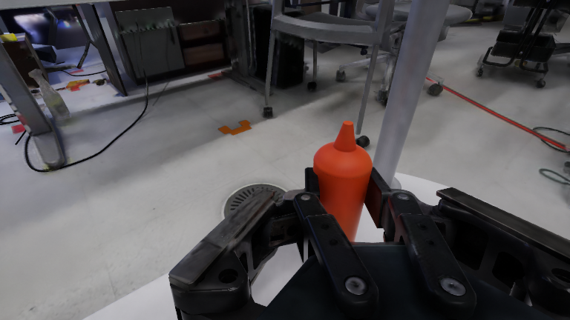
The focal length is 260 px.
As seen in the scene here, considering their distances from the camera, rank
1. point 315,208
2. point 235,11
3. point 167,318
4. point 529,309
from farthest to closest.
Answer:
point 235,11 → point 167,318 → point 315,208 → point 529,309

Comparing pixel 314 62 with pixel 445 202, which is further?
pixel 314 62

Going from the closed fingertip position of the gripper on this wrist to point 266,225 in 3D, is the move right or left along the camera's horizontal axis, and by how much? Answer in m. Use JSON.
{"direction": "left", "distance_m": 0.043}

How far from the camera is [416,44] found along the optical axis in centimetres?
19.9

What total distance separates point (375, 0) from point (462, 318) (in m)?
1.929

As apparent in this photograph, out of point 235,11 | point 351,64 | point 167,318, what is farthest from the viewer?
point 351,64

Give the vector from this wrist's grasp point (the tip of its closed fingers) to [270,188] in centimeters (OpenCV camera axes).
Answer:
(-8.7, 8.9, 77.4)

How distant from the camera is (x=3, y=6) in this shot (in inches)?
29.69

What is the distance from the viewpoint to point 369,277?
0.075m

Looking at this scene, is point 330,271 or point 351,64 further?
point 351,64

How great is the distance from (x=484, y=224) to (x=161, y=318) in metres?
0.205

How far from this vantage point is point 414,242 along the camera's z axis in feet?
0.290

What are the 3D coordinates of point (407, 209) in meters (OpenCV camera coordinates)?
(0.053, 0.021, 0.114)

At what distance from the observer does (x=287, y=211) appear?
4.88 inches

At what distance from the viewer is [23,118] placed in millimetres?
1109

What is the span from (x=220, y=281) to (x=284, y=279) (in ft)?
0.476

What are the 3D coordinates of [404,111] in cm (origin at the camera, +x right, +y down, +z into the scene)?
(10.4, -4.2, 23.0)

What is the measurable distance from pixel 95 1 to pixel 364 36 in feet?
3.034

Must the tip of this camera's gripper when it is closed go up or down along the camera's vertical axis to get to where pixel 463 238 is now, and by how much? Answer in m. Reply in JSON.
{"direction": "down", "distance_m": 0.022}

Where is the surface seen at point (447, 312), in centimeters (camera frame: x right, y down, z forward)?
(4.2, 3.9, 6.8)

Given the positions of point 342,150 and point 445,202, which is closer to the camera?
point 445,202

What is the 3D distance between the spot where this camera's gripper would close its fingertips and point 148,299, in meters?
0.166

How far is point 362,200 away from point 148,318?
0.559 feet

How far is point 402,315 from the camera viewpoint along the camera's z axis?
70mm

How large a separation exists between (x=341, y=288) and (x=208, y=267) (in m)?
0.040

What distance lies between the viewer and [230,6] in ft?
4.814

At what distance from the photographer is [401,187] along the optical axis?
0.295 m
